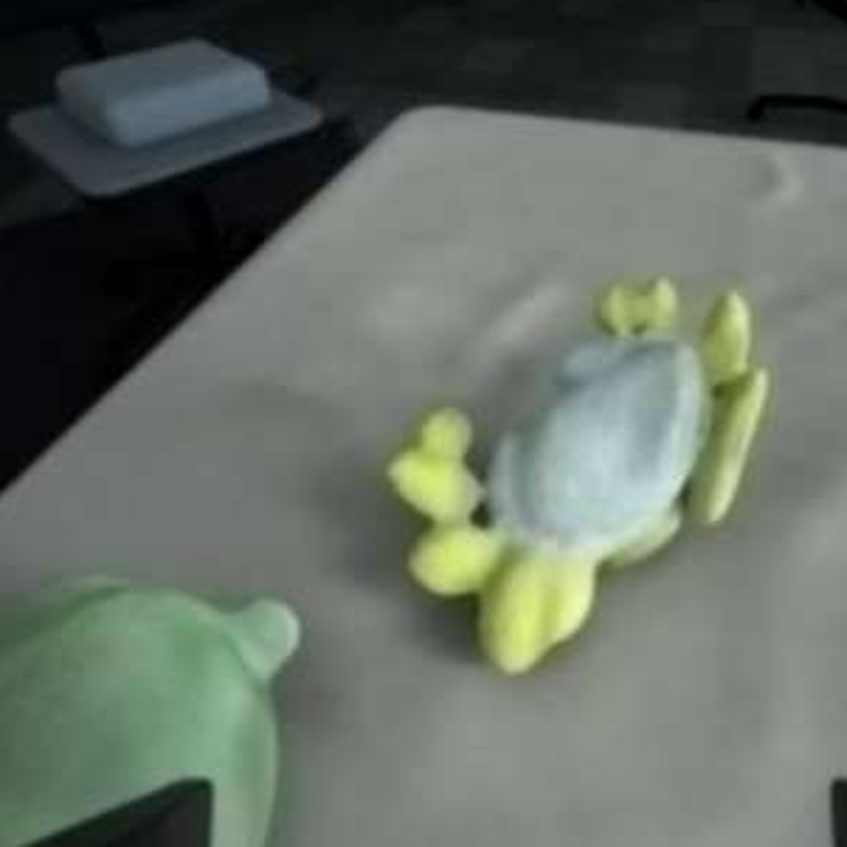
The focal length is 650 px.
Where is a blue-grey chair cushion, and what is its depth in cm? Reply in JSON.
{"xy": [215, 94], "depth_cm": 115.3}
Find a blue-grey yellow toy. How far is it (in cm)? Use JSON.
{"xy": [589, 460], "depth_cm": 18.5}
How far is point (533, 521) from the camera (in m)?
0.188
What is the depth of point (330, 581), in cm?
21.3
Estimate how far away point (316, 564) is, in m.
0.217
